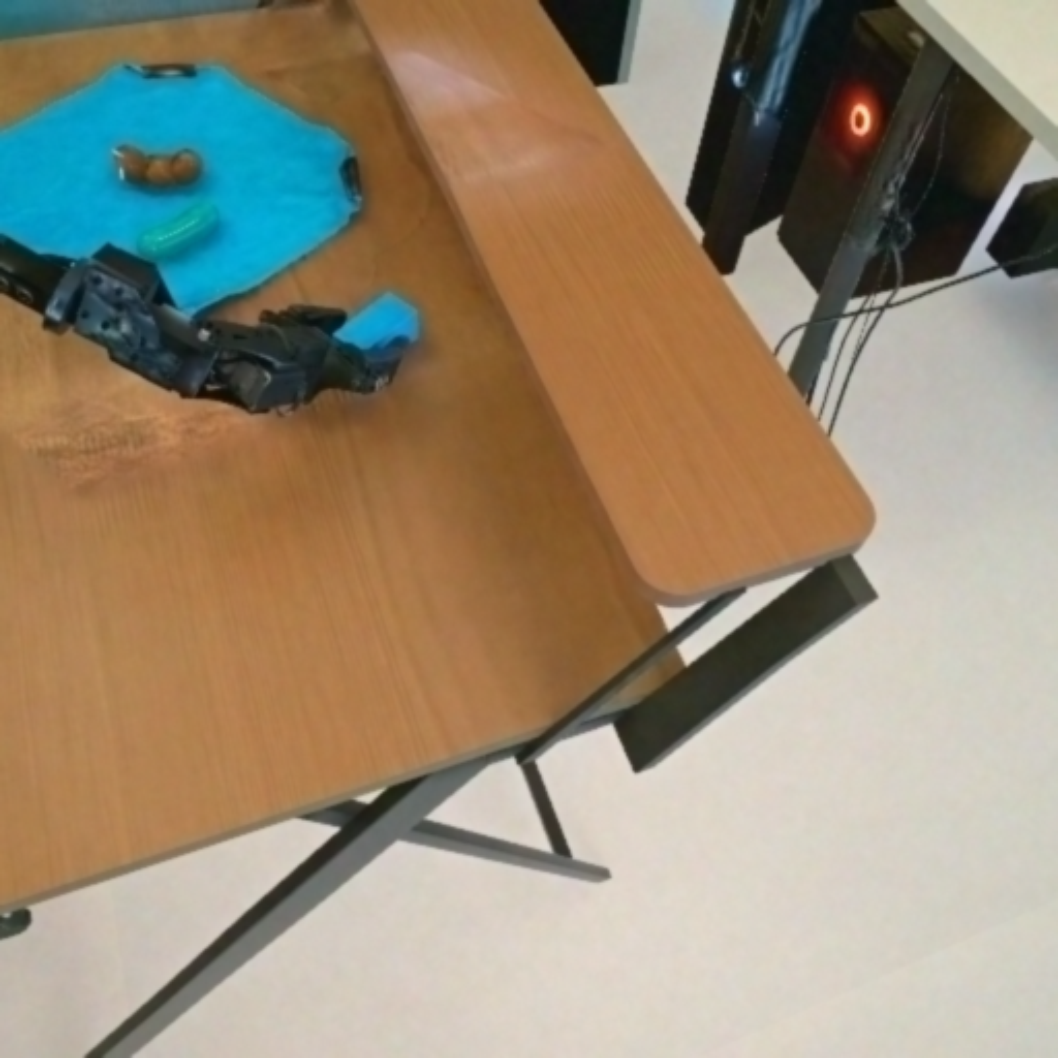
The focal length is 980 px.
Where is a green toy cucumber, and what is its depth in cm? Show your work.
Pixel: (205, 215)
Edges: (138, 252), (218, 212)
Size in the image = √((218 - 138)² + (252 - 212)²) = 89 px
Real size ≈ 7.3 cm
Depth = focal length × real size / size in the image = 980 × 7.3 / 89 = 80.4 cm
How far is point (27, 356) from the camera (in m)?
0.728
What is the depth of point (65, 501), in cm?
66.1
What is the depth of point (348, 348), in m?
0.681
